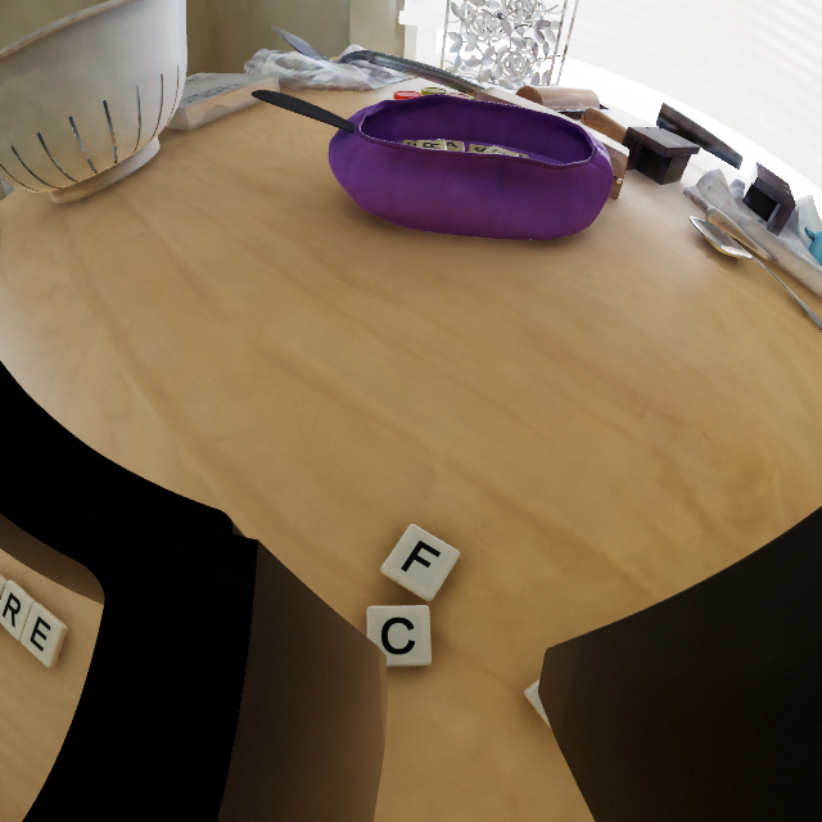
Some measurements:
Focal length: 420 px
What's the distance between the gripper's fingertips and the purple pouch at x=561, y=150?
12.3 inches
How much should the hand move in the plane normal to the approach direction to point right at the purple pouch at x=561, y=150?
right by 3.9 inches, up by 8.6 inches
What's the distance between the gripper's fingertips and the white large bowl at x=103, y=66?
14.7 inches
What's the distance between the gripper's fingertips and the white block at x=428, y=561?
2.3 inches
